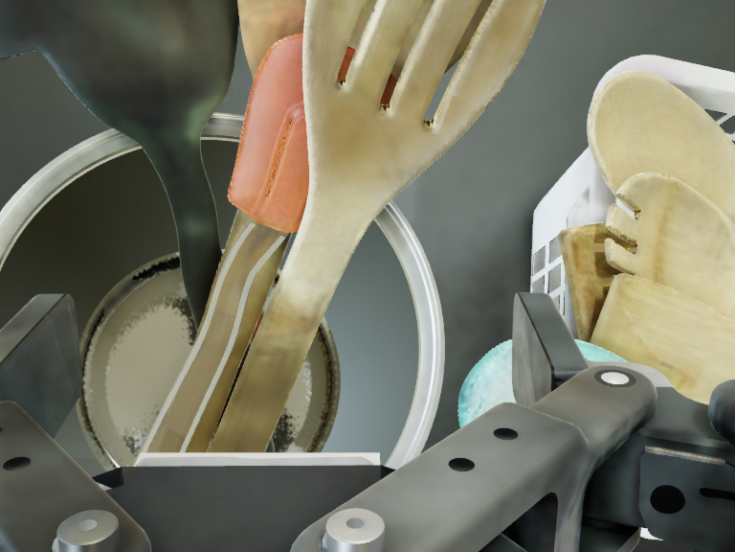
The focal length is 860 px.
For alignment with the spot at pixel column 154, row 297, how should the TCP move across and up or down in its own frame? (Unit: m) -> 0.09 meters to the left and 0.08 meters down
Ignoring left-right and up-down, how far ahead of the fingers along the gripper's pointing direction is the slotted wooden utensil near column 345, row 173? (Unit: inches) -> 3 inches
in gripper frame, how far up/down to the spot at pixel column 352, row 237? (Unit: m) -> 0.01 meters down
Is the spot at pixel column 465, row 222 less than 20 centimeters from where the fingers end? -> No
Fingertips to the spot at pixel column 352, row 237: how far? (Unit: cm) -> 9 centimeters
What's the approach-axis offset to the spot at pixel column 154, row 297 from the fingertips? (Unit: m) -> 0.22 meters
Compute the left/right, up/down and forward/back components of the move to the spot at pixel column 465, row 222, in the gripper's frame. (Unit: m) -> 0.07 meters to the right, 0.06 meters down and 0.27 meters forward
